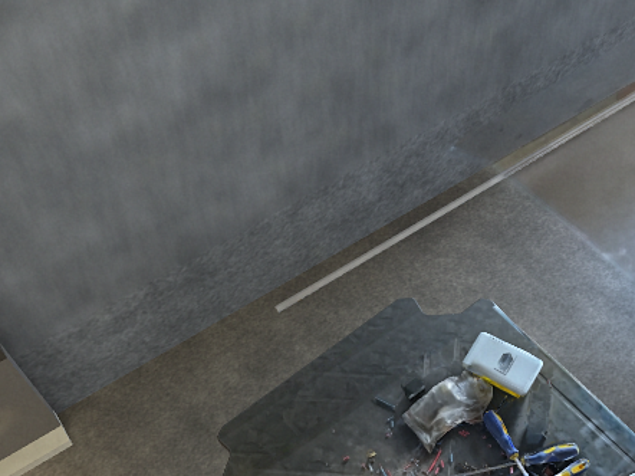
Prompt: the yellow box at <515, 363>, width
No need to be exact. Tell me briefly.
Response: The yellow box at <515, 363> is approximately 8 cm in width.

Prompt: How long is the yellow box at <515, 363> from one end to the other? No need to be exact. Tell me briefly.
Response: At full length, the yellow box at <515, 363> measures close to 12 cm.

